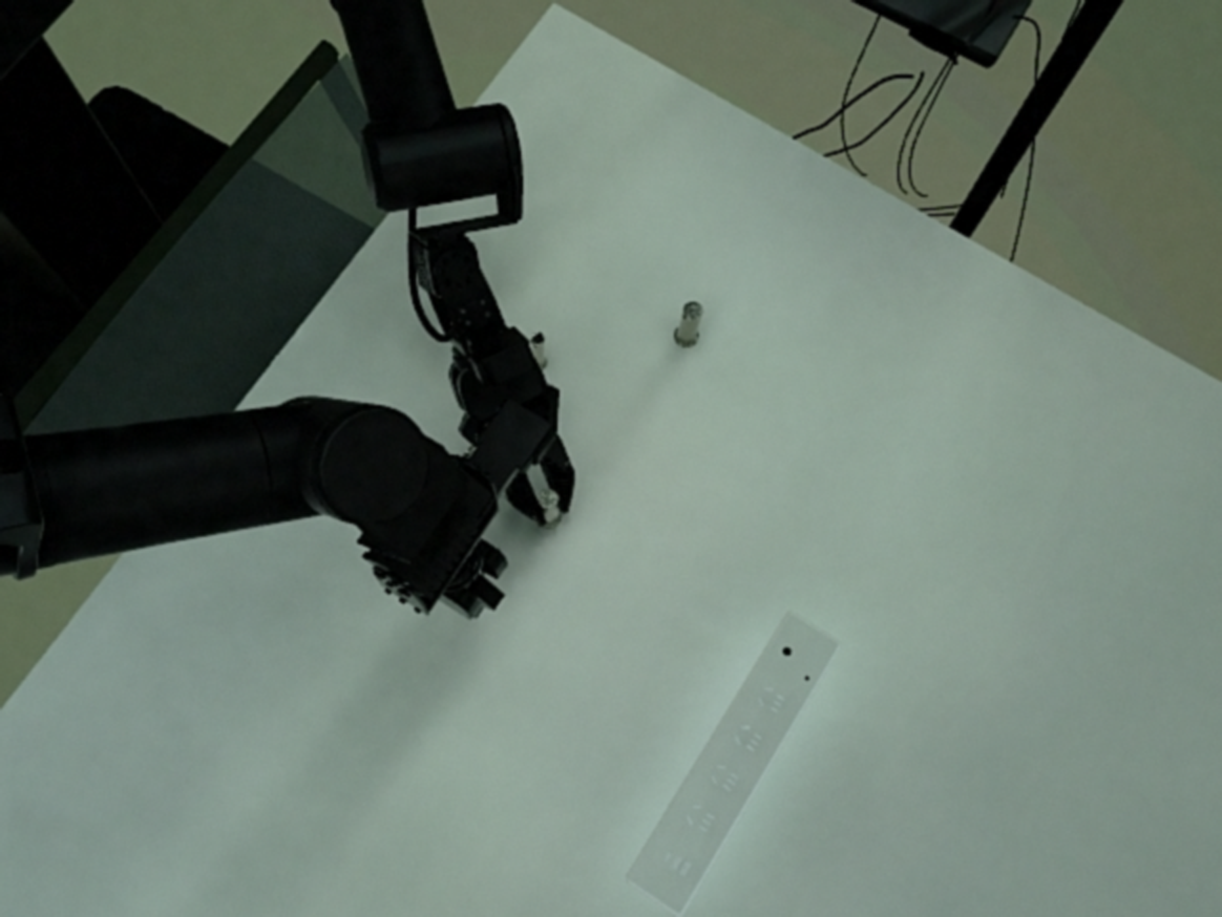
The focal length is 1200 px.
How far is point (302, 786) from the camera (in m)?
1.08
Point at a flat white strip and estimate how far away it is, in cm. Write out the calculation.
Location: (718, 778)
Opposite edges: (652, 899), (815, 626)
Apparent size = sqrt((815 - 652)**2 + (899 - 626)**2) = 318 px
Physical size ~ 29.1 cm
Depth = focal length * physical size / apparent size = 1200 * 29.1 / 318 = 109.8 cm
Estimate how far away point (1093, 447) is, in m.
1.21
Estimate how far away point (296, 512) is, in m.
0.75
